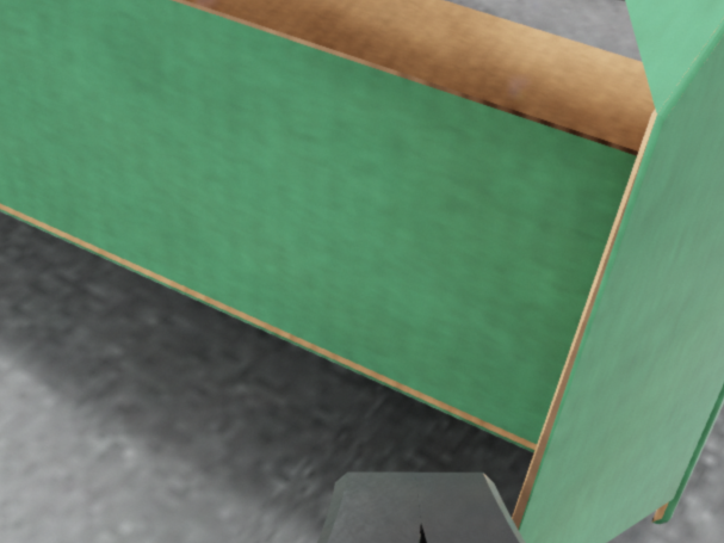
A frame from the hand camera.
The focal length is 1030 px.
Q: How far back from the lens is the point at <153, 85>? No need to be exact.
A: 7 inches
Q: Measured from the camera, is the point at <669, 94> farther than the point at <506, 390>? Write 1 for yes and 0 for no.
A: 0
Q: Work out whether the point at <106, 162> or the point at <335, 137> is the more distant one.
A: the point at <106, 162>
